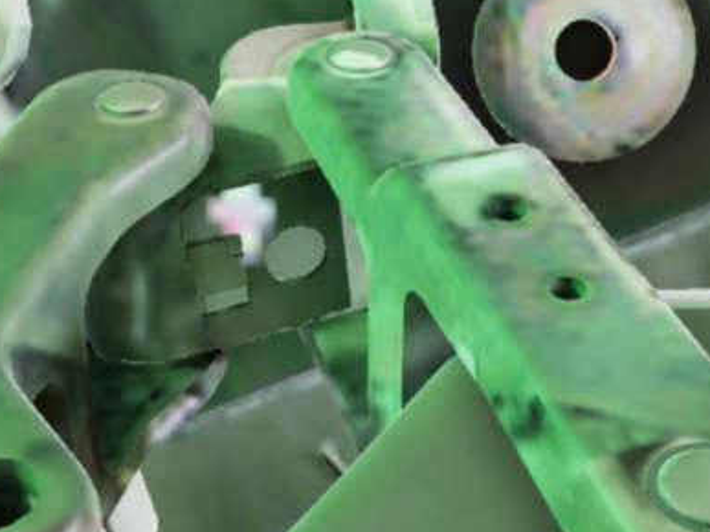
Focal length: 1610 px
farther object (the washer near (648,41) | pixel (402,384)): The washer near (648,41).
pixel (208,320) z distance from camera: 0.131 meters.
pixel (22,378) depth: 0.105 meters.
pixel (129,325) farther than pixel (461,468) by: 0.036 meters.
pixel (92,149) camera depth: 0.119 meters.
